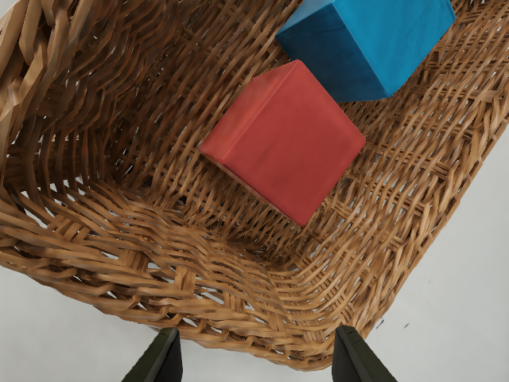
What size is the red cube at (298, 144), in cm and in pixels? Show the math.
Real span ≈ 6.3 cm
Endpoints: (237, 97), (341, 177)
Span in the image = √((341 - 237)² + (177 - 97)²) = 131 px
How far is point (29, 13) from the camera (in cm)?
6.9
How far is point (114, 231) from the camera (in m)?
0.112
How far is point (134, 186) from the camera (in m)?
0.138
